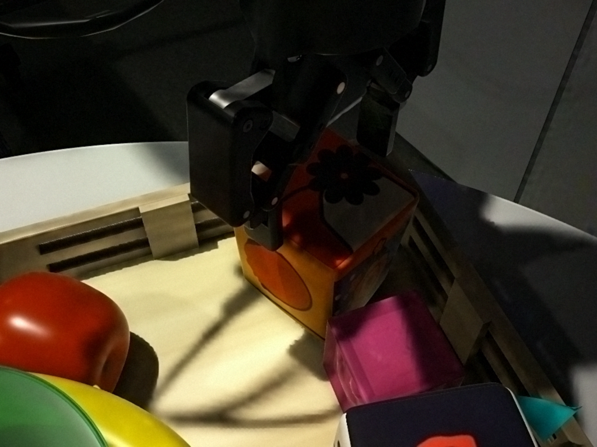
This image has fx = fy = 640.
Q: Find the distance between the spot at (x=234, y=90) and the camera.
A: roughly 0.243 meters
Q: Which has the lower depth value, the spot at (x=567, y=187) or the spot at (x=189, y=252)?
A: the spot at (x=189, y=252)
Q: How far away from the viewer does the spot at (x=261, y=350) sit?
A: roughly 0.378 meters
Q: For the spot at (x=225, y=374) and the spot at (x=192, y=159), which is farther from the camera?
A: the spot at (x=225, y=374)
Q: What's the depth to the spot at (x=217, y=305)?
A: roughly 0.397 meters
